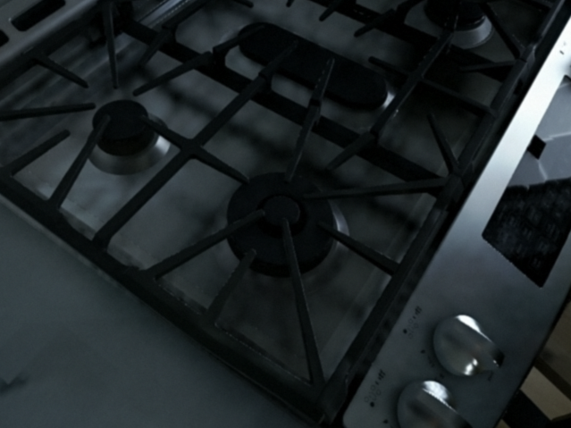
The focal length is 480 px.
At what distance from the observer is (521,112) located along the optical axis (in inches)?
22.61

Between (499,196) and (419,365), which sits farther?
(499,196)

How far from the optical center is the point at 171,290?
1.561ft

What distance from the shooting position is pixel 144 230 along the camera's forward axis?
534mm

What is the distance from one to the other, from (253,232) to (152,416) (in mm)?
193

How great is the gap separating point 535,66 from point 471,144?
0.244 m

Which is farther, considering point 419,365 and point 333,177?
point 333,177

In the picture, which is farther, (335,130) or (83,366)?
(335,130)

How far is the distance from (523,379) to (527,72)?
369 mm

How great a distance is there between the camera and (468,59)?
25.29 inches

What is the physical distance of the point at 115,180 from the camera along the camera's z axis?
0.567 meters

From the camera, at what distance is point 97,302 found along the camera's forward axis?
457 millimetres

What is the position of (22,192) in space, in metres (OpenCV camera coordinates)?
(-0.260, -0.021, 0.465)

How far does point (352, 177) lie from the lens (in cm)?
58.8

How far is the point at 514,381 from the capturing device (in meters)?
0.453

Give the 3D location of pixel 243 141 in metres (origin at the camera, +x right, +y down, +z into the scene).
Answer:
(-0.054, -0.092, 0.608)

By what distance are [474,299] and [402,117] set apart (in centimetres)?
27.7
